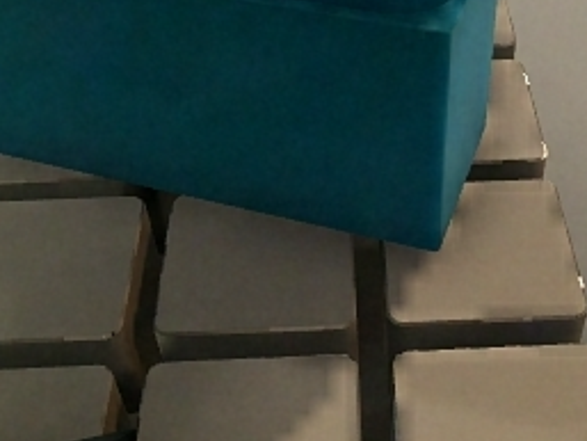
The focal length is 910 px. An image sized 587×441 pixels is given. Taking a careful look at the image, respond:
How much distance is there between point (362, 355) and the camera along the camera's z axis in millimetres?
143

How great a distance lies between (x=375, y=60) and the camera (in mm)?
112

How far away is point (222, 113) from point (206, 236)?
20mm

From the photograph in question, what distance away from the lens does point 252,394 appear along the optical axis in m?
0.117

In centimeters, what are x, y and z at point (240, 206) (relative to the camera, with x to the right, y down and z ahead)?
(-0.8, -0.2, 14.1)

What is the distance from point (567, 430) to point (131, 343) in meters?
0.061

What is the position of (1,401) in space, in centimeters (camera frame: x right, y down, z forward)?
(-3.7, 2.3, 12.0)

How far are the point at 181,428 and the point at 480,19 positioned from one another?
67mm

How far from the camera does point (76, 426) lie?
11.6 cm

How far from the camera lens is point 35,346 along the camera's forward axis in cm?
12.7

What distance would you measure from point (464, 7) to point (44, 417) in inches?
2.87

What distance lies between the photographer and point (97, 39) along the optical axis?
0.418 feet

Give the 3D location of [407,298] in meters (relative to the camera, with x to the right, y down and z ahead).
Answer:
(0.016, 0.011, 0.126)

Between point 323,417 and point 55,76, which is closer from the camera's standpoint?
point 323,417

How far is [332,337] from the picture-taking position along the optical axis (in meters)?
0.125

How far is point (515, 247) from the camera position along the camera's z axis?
131 millimetres

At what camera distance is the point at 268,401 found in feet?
0.382

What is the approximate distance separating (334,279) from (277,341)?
12 mm
